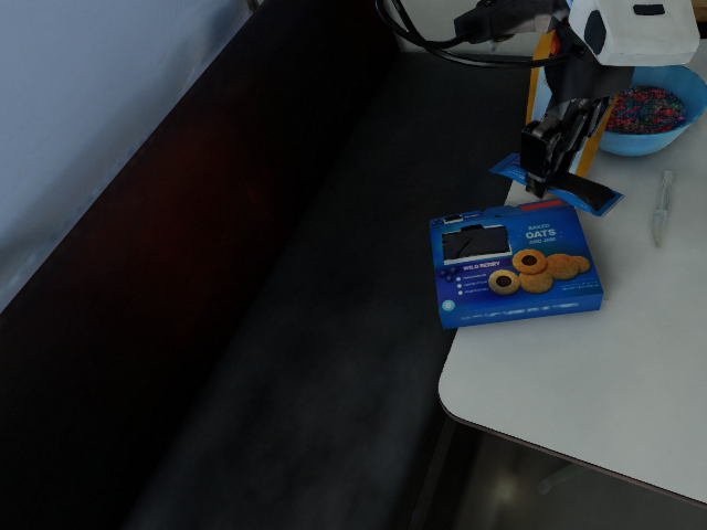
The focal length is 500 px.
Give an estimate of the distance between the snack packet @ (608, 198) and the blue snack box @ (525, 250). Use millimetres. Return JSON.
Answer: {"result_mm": 153}
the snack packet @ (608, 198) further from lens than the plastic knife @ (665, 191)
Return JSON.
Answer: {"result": false}
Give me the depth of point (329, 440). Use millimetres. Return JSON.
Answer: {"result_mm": 886}
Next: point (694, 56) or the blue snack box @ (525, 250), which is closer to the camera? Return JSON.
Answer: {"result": "blue snack box @ (525, 250)"}
